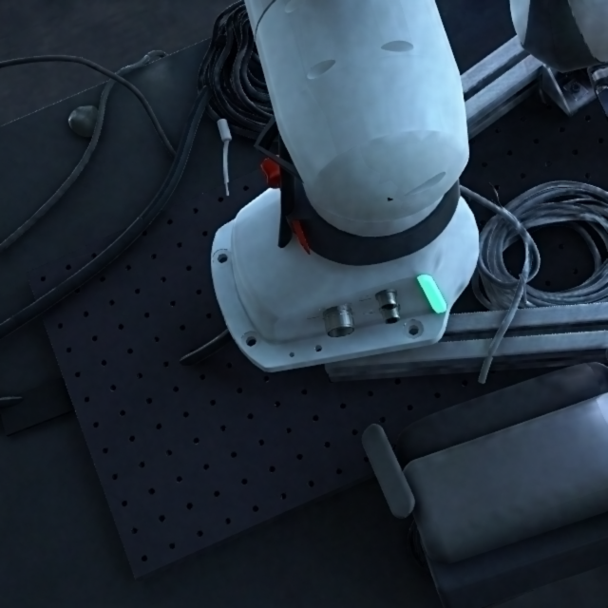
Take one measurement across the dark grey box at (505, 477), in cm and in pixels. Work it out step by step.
Real size ≈ 15.3 cm
Endpoints: (482, 396), (538, 588)
Size in the image = √((538 − 482)² + (588 − 396)²) = 200 px
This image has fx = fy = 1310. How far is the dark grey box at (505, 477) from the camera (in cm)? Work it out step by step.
Depth = focal length × real size / size in the image = 1310 × 15.3 / 200 = 100.2 cm
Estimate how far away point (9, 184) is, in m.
1.25
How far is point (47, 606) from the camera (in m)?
1.10
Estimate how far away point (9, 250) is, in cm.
122.9
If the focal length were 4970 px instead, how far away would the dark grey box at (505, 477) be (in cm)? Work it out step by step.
Depth = focal length × real size / size in the image = 4970 × 15.3 / 200 = 380.2 cm
